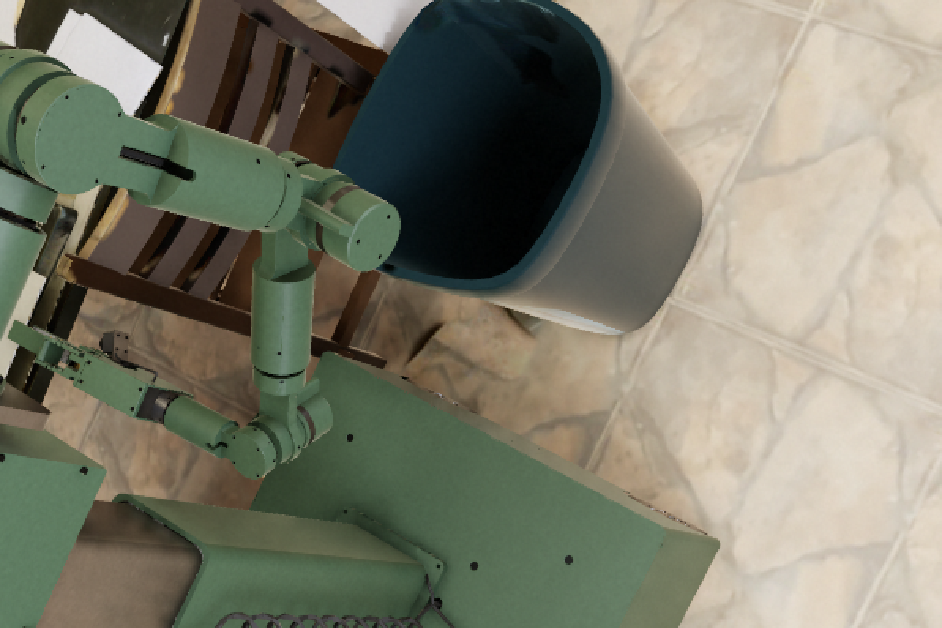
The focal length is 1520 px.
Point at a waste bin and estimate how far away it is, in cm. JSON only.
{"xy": [519, 182], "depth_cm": 228.2}
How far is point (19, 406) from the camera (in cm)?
124.3
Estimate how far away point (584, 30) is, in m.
1.79
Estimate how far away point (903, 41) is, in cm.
214.4
